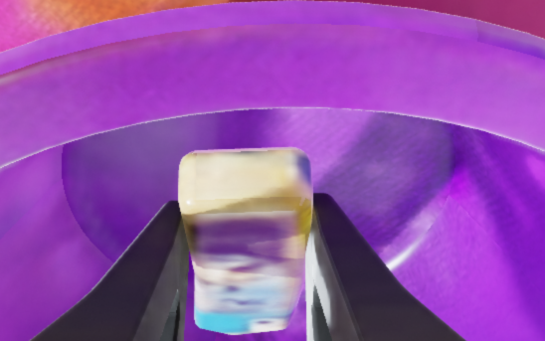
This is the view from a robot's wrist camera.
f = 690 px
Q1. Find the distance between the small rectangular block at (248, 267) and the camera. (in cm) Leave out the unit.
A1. 12.3

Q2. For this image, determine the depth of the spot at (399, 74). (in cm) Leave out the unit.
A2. 7.0

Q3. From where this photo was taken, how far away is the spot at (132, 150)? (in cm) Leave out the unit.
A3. 15.7

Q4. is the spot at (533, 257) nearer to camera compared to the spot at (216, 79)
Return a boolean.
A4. False

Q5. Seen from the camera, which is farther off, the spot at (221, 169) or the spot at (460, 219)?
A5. spot at (460, 219)

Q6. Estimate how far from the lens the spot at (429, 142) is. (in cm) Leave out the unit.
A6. 15.9

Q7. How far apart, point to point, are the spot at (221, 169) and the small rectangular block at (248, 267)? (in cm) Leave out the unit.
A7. 3.1

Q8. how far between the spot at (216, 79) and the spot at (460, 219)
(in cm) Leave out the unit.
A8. 11.2

